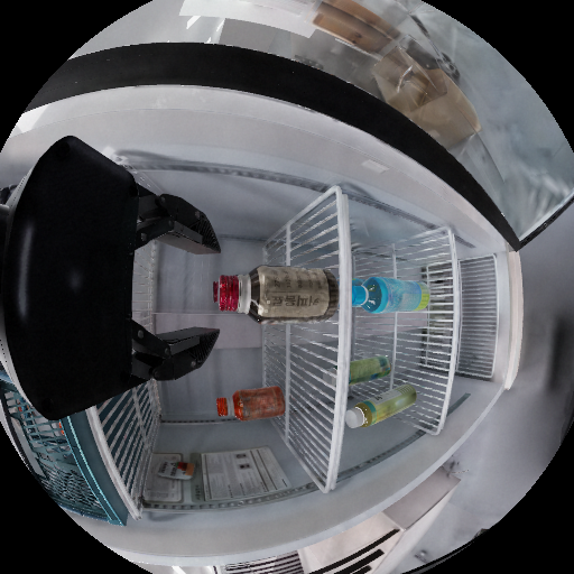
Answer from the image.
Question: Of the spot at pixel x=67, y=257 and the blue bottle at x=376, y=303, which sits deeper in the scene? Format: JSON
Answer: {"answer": "blue bottle at x=376, y=303"}

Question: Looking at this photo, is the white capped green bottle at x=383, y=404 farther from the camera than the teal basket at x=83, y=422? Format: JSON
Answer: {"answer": true}

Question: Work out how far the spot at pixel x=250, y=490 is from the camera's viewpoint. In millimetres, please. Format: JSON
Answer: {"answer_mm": 236}

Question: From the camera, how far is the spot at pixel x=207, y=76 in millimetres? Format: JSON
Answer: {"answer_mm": 96}

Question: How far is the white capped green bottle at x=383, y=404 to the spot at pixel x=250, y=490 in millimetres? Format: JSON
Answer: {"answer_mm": 291}

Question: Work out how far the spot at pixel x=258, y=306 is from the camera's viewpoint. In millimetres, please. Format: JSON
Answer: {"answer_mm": 210}

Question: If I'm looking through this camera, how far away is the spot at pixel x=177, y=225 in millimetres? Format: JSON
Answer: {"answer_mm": 115}

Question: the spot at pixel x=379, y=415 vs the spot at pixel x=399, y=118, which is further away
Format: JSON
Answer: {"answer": "spot at pixel x=379, y=415"}

